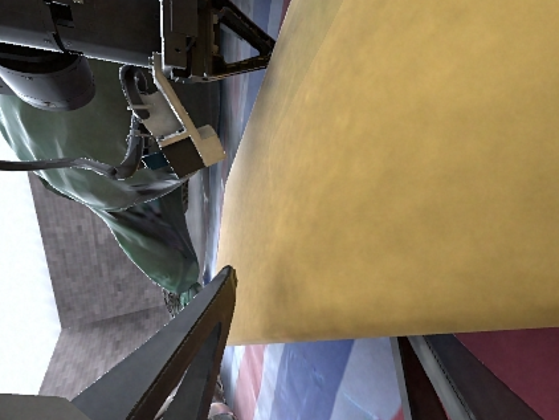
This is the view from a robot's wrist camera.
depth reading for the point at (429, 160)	41 mm.
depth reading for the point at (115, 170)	186 mm.
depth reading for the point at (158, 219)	693 mm.
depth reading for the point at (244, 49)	343 mm.
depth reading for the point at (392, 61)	53 mm.
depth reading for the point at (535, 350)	82 mm.
